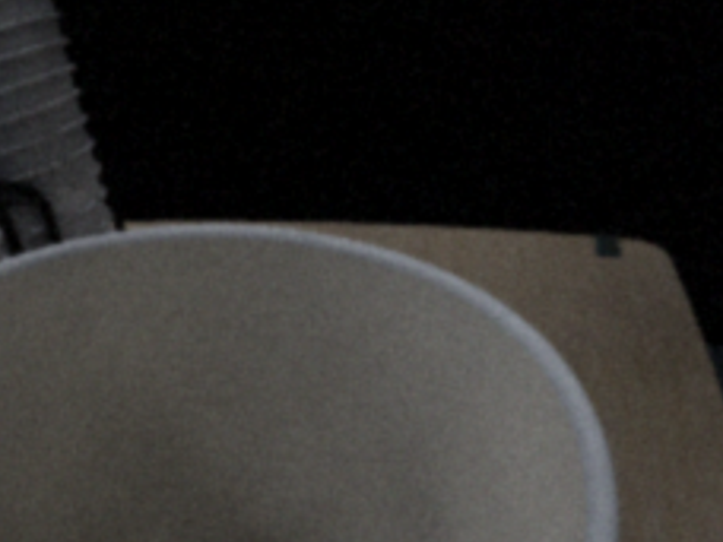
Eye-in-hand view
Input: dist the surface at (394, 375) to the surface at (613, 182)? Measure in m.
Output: 1.56
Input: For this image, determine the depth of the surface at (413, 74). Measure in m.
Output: 1.50
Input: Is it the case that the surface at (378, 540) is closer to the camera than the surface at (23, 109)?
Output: yep
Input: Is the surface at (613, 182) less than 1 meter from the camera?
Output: nope
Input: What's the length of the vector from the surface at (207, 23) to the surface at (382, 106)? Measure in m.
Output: 0.54
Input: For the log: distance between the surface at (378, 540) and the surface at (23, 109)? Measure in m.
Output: 0.24
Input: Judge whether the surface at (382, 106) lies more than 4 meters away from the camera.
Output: nope
